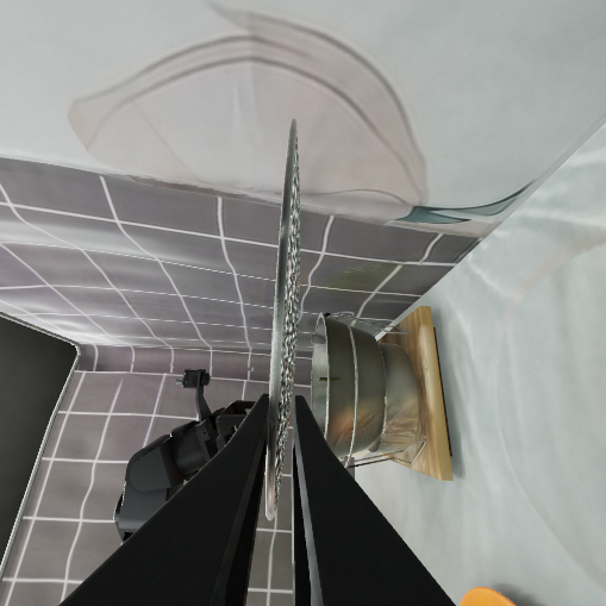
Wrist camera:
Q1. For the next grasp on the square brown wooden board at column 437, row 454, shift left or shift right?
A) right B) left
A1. A) right

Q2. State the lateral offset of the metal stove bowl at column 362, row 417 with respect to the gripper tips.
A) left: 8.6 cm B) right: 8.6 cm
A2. B) right: 8.6 cm

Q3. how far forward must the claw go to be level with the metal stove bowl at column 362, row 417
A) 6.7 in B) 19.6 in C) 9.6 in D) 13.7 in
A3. A) 6.7 in

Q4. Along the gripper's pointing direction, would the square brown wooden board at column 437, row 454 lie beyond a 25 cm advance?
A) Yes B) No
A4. B) No

